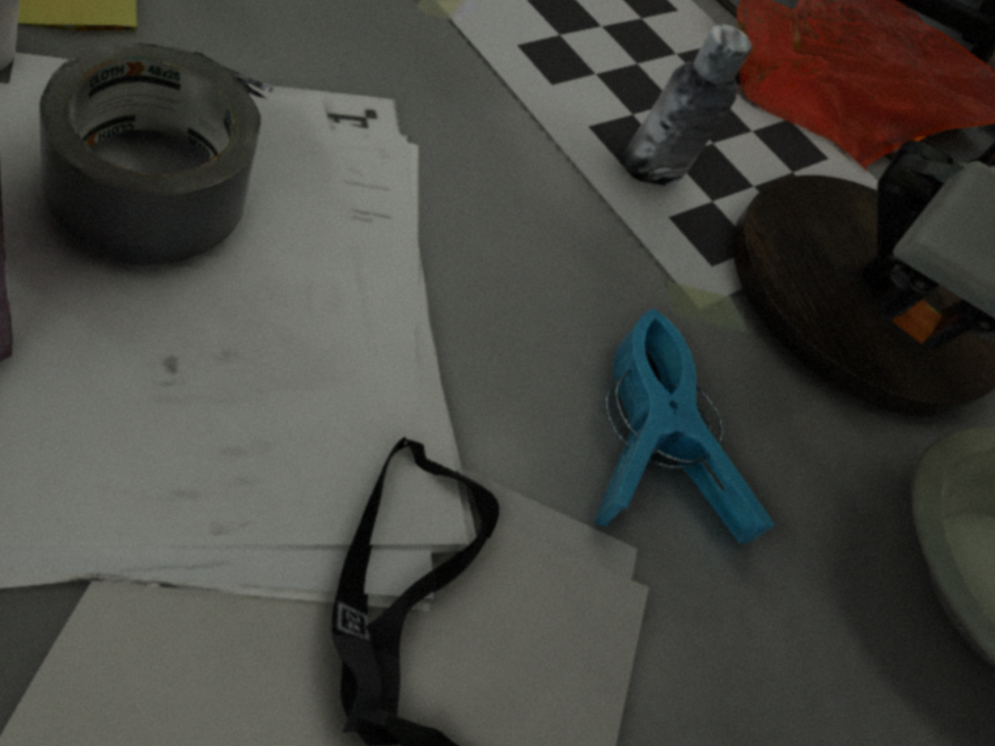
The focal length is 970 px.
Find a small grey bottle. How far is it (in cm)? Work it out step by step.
Position in the image: (702, 109)
Endpoints: (645, 181), (708, 79)
Size in pixels = sqrt((708 - 645)^2 + (181 - 79)^2) = 120 px
Physical size ≈ 7.5 cm
Distance = focal length * physical size / size in pixels = 970 * 7.5 / 120 = 60.6 cm
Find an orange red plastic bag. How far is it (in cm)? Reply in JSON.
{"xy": [858, 41], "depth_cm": 72.1}
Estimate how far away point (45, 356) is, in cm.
42.6
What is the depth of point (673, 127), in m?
0.57
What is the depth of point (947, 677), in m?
0.45
